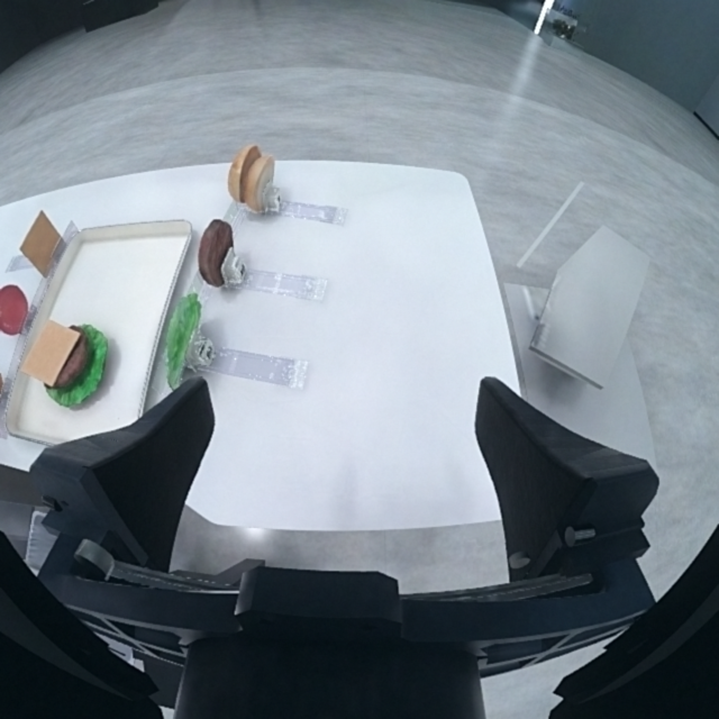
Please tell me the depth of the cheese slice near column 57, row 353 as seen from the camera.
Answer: 356 millimetres.
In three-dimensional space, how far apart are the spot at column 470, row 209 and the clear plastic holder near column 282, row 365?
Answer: 423 millimetres.
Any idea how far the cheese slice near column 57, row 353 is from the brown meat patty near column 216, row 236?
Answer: 262 millimetres.
